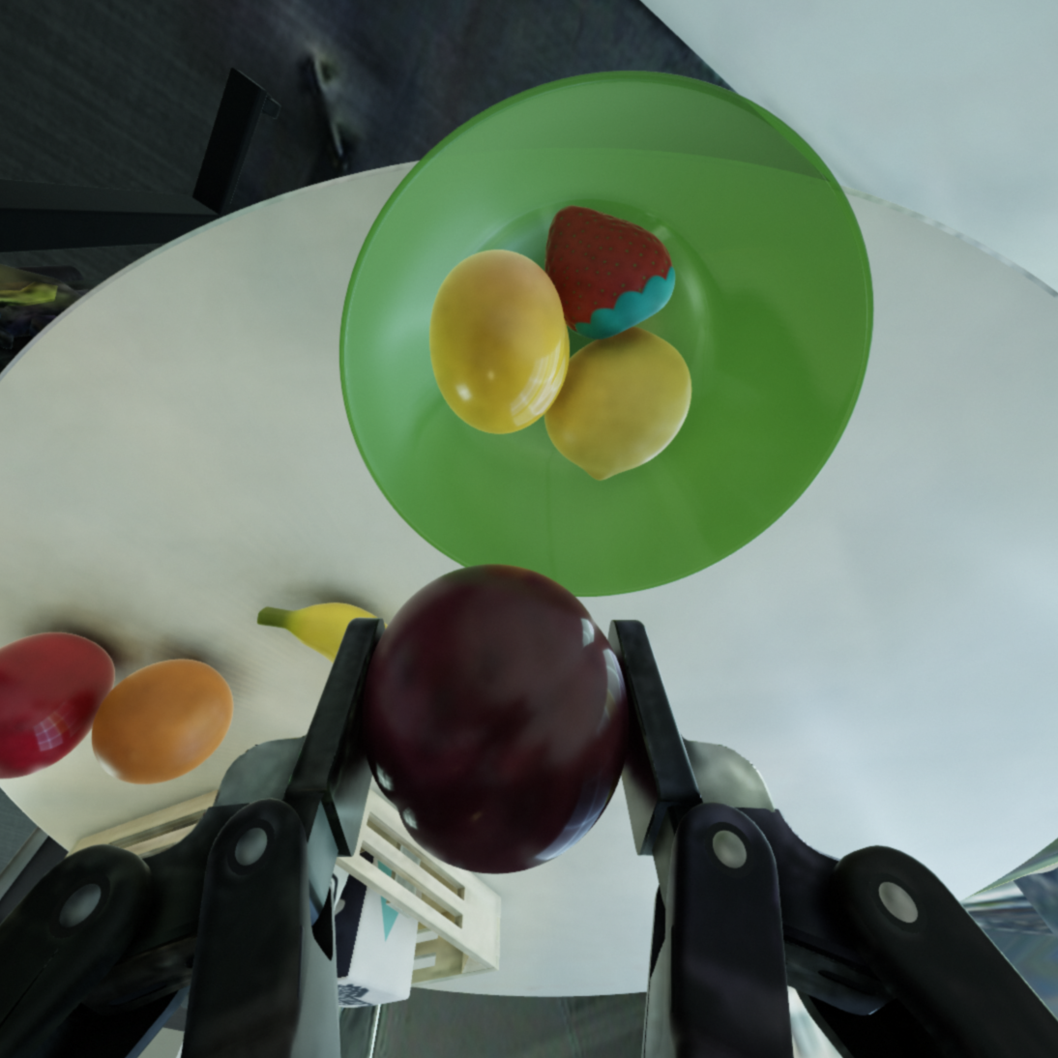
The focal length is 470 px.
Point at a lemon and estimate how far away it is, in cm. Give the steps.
Location: (649, 382)
Opposite edges: (573, 463), (664, 340)
Span in pixels = √((664 - 573)² + (463 - 340)²) = 153 px
Real span ≈ 5.8 cm
Depth = focal length · real span / span in pixels = 470 · 5.8 / 153 = 17.8 cm
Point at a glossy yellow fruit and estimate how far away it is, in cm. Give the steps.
Location: (518, 353)
Opposite edges: (477, 253), (519, 430)
Span in pixels = √((519 - 477)² + (430 - 253)²) = 182 px
Real span ≈ 6.1 cm
Depth = focal length · real span / span in pixels = 470 · 6.1 / 182 = 15.8 cm
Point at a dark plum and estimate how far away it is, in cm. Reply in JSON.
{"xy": [471, 735], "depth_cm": 7.3}
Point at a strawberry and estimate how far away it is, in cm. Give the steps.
Location: (614, 277)
Opposite edges: (584, 207), (632, 325)
Span in pixels = √((632 - 584)² + (325 - 207)²) = 127 px
Real span ≈ 4.5 cm
Depth = focal length · real span / span in pixels = 470 · 4.5 / 127 = 16.7 cm
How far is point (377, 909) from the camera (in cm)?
40.2
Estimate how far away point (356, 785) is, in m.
0.085
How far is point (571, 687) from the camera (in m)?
0.079
